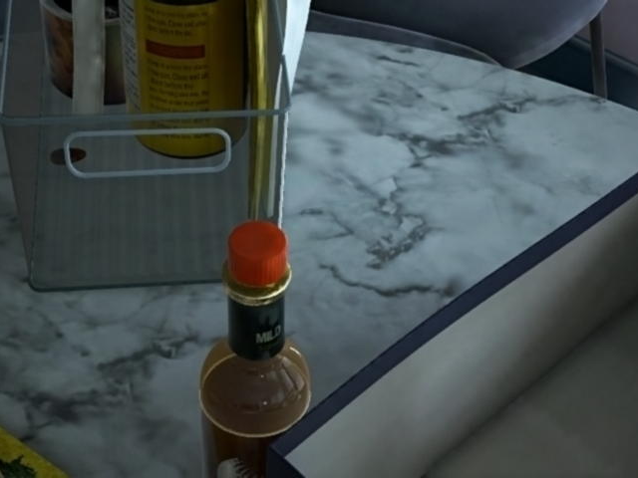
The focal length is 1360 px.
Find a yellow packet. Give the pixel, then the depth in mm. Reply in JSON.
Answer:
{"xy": [261, 29], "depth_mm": 692}

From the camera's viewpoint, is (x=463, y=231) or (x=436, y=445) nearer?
(x=436, y=445)

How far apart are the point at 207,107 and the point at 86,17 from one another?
87 mm

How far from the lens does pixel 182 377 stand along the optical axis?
0.715m

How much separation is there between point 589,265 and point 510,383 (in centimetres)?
7.3

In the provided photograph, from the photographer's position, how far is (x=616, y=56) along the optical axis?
6.626 ft

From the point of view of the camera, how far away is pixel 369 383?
1.914ft

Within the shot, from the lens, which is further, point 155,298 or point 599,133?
point 599,133

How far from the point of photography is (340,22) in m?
1.448

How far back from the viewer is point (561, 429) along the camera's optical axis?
0.699 metres

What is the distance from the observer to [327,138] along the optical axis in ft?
2.818

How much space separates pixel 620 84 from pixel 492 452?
144.0 cm

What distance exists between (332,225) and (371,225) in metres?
0.023

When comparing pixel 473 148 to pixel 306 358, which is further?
pixel 473 148

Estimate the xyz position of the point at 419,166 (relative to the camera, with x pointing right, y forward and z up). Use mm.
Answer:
(62, 844, 45)

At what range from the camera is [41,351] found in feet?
2.375

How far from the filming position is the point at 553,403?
0.711m

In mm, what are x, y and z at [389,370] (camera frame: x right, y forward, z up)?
(31, 592, -58)
